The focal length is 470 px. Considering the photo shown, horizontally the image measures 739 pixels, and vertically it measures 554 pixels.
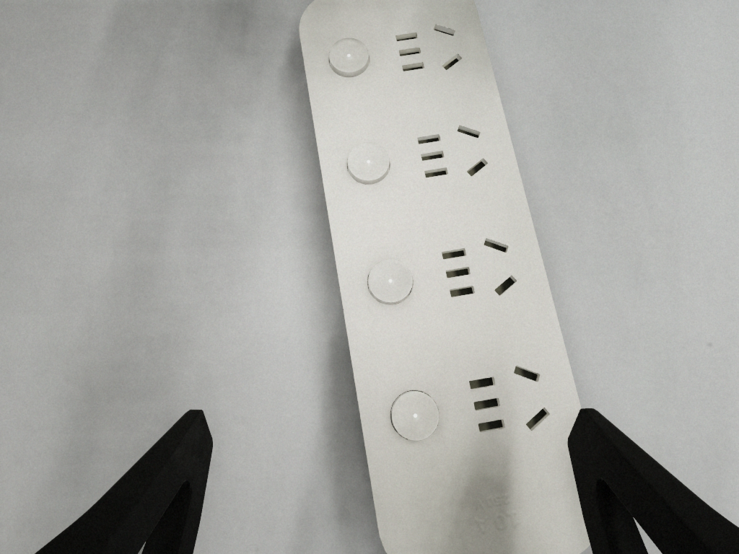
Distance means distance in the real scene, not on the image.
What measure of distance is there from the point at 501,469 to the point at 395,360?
0.045m

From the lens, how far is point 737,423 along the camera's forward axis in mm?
170

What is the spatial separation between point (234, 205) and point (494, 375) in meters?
0.120

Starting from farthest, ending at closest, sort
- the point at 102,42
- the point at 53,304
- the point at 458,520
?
the point at 102,42
the point at 53,304
the point at 458,520

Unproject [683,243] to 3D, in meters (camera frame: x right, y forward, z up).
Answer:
(0.125, 0.186, 0.013)

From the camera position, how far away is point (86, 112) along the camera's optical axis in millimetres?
200

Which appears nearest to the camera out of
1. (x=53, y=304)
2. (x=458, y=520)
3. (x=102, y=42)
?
(x=458, y=520)

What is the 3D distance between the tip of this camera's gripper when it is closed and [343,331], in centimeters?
6.9

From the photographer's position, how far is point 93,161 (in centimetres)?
19.5

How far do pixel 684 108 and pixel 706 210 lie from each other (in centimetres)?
4.6

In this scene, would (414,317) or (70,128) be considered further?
(70,128)

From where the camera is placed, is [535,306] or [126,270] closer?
[535,306]

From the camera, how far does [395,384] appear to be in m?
0.144

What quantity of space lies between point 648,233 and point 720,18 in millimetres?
110

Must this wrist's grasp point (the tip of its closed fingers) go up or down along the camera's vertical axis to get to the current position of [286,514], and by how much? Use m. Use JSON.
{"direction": "down", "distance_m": 0.048}

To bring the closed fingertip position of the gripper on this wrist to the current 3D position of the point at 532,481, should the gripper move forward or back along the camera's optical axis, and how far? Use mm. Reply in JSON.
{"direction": "forward", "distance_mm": 24}

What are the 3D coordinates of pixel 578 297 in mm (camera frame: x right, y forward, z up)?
(81, 181, -8)

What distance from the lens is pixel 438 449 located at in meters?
0.140

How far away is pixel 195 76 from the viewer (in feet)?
0.668

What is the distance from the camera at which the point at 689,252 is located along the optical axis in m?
0.185

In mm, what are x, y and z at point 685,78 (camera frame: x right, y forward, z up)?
(137, 202, 86)

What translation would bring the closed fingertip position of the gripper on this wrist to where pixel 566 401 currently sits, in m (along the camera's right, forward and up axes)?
(0.055, 0.029, -0.002)

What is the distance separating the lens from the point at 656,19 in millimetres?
209

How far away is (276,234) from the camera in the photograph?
0.188 meters

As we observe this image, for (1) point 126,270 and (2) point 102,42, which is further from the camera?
(2) point 102,42

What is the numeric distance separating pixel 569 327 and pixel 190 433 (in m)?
0.139

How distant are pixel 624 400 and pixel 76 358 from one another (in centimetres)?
20.6
